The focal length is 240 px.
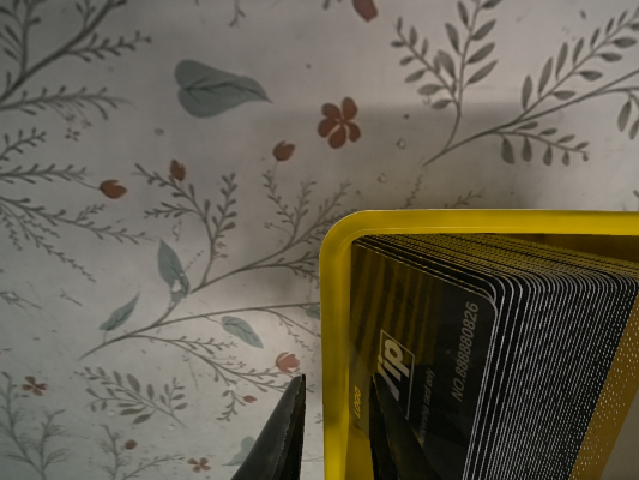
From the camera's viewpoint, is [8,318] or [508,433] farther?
[8,318]

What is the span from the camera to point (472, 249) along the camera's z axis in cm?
6.8

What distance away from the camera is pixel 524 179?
0.282 ft

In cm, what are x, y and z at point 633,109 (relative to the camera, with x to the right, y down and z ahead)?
(11.6, -4.8, 7.6)

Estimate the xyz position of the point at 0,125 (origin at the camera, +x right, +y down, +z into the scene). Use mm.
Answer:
(-116, -43, 102)

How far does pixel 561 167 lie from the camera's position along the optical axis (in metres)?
0.083

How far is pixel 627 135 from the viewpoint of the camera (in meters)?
0.078

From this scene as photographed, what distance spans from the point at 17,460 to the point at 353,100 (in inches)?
10.28

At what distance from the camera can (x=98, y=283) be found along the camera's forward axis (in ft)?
0.386

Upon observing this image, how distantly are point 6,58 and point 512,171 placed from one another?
18.7cm

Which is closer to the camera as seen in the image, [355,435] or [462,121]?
[462,121]

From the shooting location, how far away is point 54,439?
148 mm

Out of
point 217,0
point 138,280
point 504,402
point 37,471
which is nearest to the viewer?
point 504,402

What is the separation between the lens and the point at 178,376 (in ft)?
0.422

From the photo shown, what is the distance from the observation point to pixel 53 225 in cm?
11.2

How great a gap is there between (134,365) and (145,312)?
0.104 feet

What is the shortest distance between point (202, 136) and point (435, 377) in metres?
0.113
